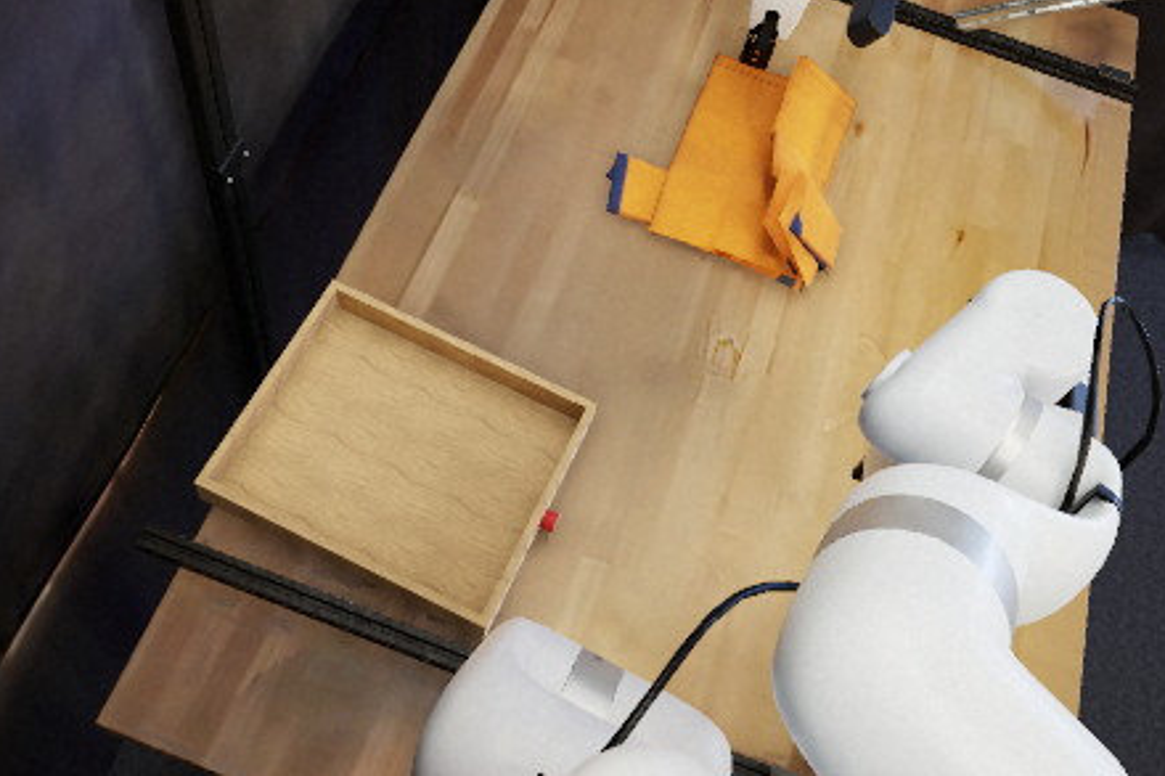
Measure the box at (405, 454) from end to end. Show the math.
Real size ≈ 29.2 cm
Edges: (262, 383), (552, 528)
Apparent size = √((552 − 262)² + (528 − 383)²) = 324 px
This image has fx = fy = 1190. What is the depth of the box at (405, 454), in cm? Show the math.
Distance = focal length × real size / apparent size = 1190 × 29.2 / 324 = 107.2 cm
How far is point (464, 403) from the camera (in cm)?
112.3
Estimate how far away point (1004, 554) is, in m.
0.52
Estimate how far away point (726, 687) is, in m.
1.02
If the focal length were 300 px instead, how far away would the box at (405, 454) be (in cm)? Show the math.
Distance = focal length × real size / apparent size = 300 × 29.2 / 324 = 27.0 cm
